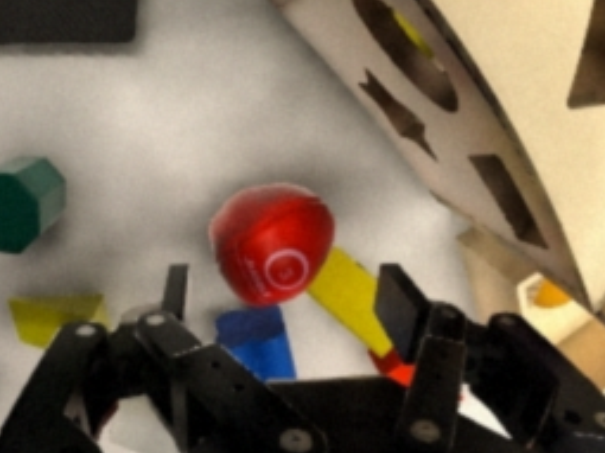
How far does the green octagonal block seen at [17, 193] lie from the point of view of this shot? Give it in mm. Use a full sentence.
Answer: Relative to the camera, the green octagonal block seen at [17, 193] sits at a depth of 162mm.
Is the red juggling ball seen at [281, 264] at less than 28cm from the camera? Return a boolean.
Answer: True
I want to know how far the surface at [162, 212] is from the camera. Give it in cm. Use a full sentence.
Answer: The camera is separated from the surface at [162, 212] by 21.8cm.
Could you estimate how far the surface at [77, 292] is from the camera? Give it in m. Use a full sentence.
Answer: The depth of the surface at [77, 292] is 0.223m.
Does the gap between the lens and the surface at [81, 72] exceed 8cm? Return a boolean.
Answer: True
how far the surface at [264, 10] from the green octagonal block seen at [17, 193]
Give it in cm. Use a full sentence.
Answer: The surface at [264, 10] and the green octagonal block seen at [17, 193] are 13.8cm apart.
